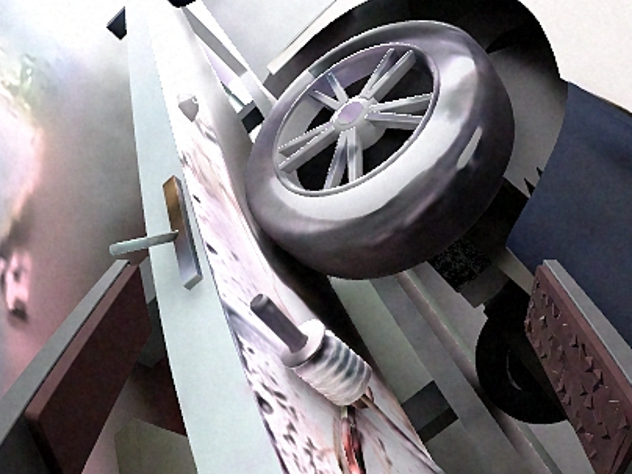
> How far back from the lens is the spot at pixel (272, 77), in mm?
1436
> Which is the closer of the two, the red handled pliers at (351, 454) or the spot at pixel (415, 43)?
red handled pliers at (351, 454)
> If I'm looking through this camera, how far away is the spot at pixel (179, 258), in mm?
773
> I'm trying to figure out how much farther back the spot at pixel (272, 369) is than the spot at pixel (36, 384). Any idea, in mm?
588
